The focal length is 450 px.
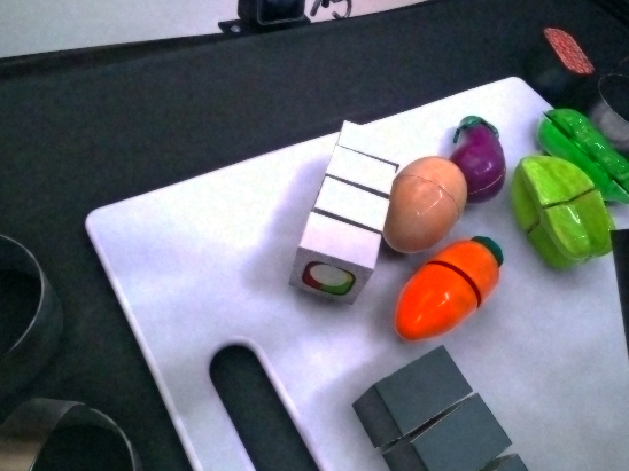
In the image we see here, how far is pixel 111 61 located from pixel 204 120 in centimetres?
8.0

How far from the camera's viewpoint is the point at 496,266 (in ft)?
0.749

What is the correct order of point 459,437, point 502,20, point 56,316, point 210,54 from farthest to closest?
point 502,20 > point 210,54 > point 56,316 > point 459,437

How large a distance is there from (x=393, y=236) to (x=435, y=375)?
7.8 cm

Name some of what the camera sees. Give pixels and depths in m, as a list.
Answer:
- round metal container (32,422): 0.127 m
- light green toy (561,230): 0.250 m
- green pea pod (607,164): 0.302 m

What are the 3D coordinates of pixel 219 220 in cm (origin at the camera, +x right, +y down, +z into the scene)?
(-5.1, -0.8, 24.4)

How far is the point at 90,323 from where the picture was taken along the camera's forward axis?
0.690 feet

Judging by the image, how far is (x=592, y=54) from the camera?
45.4cm

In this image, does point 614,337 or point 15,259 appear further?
point 614,337

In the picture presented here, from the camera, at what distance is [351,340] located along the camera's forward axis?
0.731 feet

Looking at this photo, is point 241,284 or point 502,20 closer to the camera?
point 241,284

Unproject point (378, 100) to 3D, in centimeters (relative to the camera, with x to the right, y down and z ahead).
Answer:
(4.9, -10.4, 34.0)

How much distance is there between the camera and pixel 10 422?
4.95 inches

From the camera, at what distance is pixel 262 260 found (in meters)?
0.237

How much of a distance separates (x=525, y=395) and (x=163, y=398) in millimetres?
173

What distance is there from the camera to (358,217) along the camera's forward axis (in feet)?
0.716

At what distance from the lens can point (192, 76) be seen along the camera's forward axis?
12.28 inches

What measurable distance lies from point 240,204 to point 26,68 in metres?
0.169
